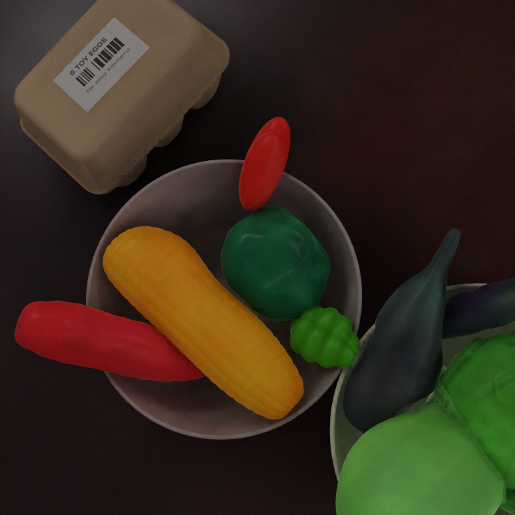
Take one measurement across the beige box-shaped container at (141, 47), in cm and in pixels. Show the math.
Real span ≈ 13.6 cm
Edge pixels: (52, 158), (188, 13)
Apparent span = √((188 - 52)² + (158 - 13)²) = 199 px
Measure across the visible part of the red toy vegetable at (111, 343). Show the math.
Real span ≈ 3.3 cm
Edge pixels: (105, 371), (117, 316)
Apparent span = √((117 - 105)² + (371 - 316)²) = 56 px
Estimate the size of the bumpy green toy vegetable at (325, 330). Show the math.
Real span ≈ 3.4 cm
Edge pixels: (320, 364), (330, 307)
Apparent span = √((330 - 320)² + (364 - 307)²) = 58 px
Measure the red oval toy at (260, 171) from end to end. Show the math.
Real span ≈ 5.8 cm
Edge pixels: (246, 209), (282, 118)
Apparent span = √((282 - 246)² + (209 - 118)²) = 98 px
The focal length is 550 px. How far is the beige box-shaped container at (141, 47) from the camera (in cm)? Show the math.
Depth = focal length × real span / apparent span = 550 × 13.6 / 199 = 37.6 cm
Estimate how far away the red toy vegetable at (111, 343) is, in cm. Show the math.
Depth = focal length × real span / apparent span = 550 × 3.3 / 56 = 32.4 cm
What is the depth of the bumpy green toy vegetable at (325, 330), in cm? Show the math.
Depth = focal length × real span / apparent span = 550 × 3.4 / 58 = 32.2 cm
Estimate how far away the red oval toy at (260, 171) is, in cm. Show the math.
Depth = focal length × real span / apparent span = 550 × 5.8 / 98 = 32.6 cm
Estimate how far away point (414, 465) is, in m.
0.255
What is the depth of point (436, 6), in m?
0.419
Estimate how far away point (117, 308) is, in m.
0.370
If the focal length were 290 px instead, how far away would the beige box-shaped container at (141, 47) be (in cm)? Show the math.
Depth = focal length × real span / apparent span = 290 × 13.6 / 199 = 19.8 cm
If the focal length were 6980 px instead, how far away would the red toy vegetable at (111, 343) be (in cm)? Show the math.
Depth = focal length × real span / apparent span = 6980 × 3.3 / 56 = 411.3 cm
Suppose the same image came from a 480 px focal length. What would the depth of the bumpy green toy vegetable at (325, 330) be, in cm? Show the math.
Depth = focal length × real span / apparent span = 480 × 3.4 / 58 = 28.1 cm
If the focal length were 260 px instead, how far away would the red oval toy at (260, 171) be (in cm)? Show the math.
Depth = focal length × real span / apparent span = 260 × 5.8 / 98 = 15.4 cm
